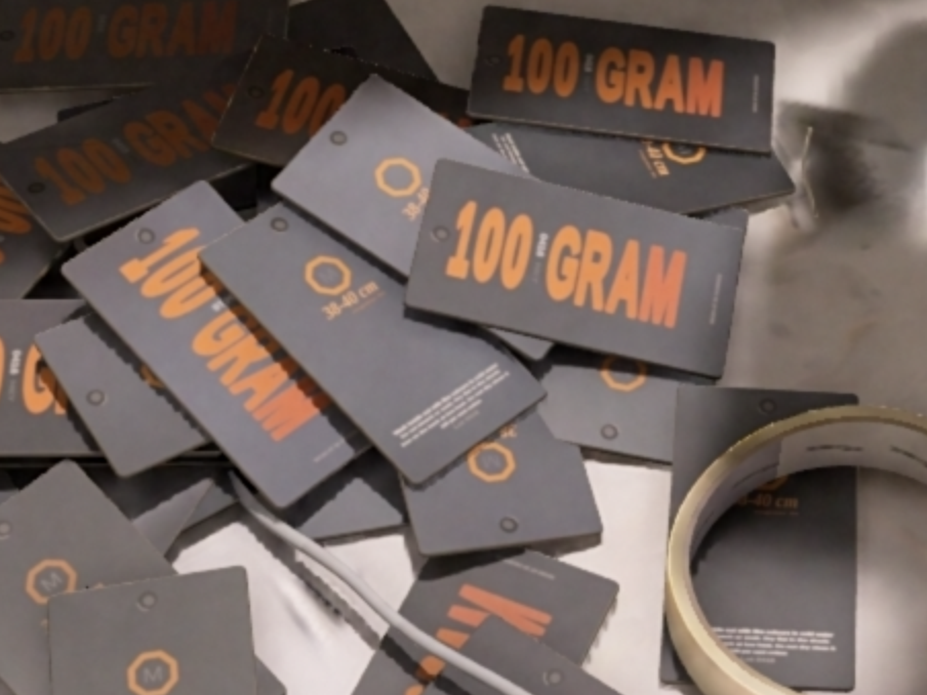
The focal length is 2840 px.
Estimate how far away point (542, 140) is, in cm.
83.0
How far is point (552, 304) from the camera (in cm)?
78.3
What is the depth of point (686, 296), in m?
0.80
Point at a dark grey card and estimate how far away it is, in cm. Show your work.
Location: (683, 101)
Edge pixels: (473, 60), (772, 99)
Size in pixels = √((772 - 473)² + (99 - 60)²) = 302 px
Physical size ≈ 9.0 cm
Depth = focal length × physical size / size in pixels = 2840 × 9.0 / 302 = 84.6 cm
